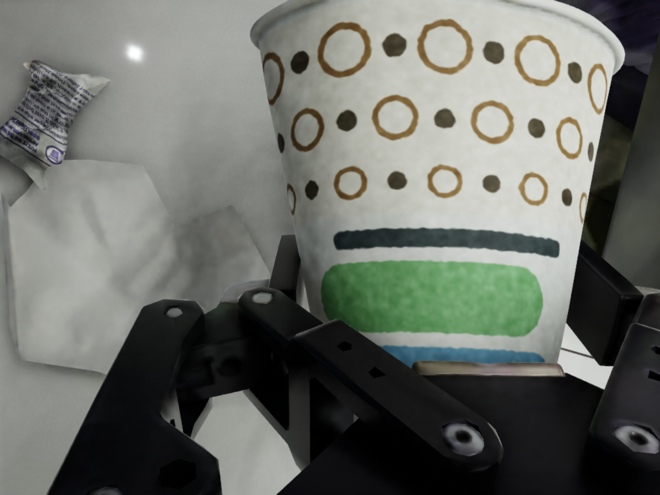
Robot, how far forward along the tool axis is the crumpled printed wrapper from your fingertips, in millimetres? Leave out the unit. 62
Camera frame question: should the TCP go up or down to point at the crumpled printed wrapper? up
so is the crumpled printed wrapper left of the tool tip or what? Yes
